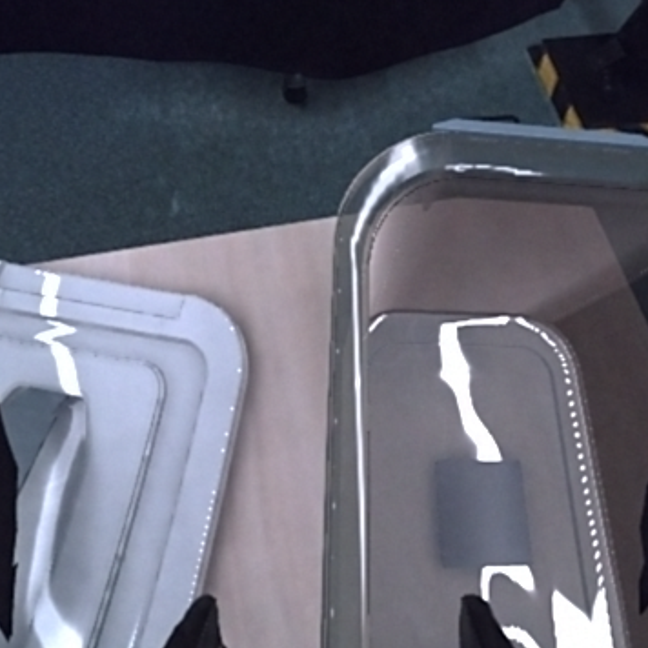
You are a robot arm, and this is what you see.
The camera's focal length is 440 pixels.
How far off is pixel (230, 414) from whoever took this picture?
215mm.
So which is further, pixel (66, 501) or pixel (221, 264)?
Pixel (221, 264).
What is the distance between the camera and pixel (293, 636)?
208mm.
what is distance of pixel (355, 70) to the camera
991mm.
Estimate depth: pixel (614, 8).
1151mm.
